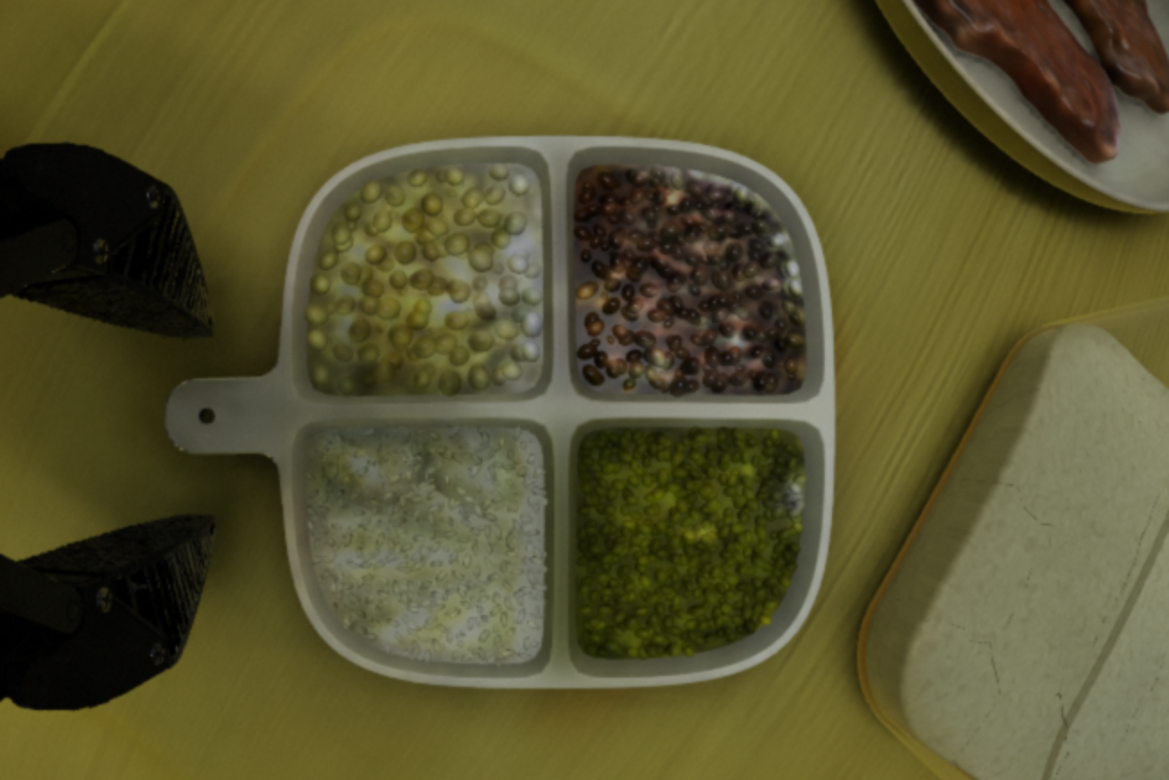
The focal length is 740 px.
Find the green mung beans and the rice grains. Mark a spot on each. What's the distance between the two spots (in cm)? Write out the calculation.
Green mung beans: pixel (617, 633), depth ≈ 21.6 cm
Rice grains: pixel (348, 454), depth ≈ 21.6 cm
Gap across the image ≈ 9.6 cm
Depth gap = 21.6 − 21.6 = 0.0 cm
Straight-line distance = √(gap across the image² + depth gap²) = √(9.6² + 0.0²) = 9.6 cm
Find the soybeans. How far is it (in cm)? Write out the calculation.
Location: (456, 354)
Opposite edges: (412, 353), (543, 348)
Apparent size = √((543 − 412)² + (353 − 348)²) = 131 px
Real size ≈ 3.8 cm
Distance = focal length × real size / apparent size = 740 × 3.8 / 131 = 21.5 cm
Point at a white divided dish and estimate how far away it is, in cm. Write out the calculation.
Location: (248, 409)
Opposite edges: (500, 136), (500, 688)
Apparent size = 688 − 136 = 552 px
Real size ≈ 16.5 cm
Distance = focal length × real size / apparent size = 740 × 16.5 / 552 = 22.1 cm
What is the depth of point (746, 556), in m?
0.22
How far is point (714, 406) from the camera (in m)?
0.20
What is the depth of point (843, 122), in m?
0.22
